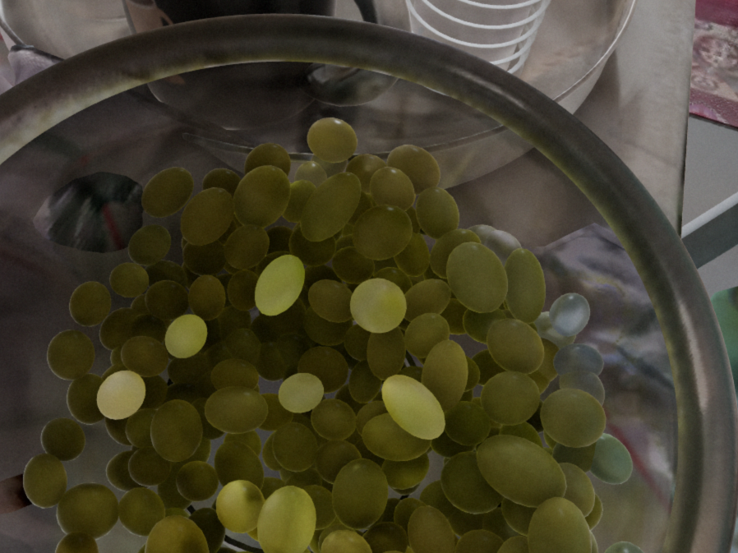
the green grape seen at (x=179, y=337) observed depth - 25.1 cm
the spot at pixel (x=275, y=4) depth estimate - 28.2 cm
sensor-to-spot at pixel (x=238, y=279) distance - 27.0 cm
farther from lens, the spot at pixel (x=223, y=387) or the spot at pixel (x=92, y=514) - the spot at pixel (x=223, y=387)
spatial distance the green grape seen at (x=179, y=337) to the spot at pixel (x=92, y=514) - 6.5 cm
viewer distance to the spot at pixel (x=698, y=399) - 20.4 cm
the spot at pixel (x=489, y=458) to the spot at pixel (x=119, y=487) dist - 12.9 cm
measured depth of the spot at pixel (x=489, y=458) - 21.4 cm
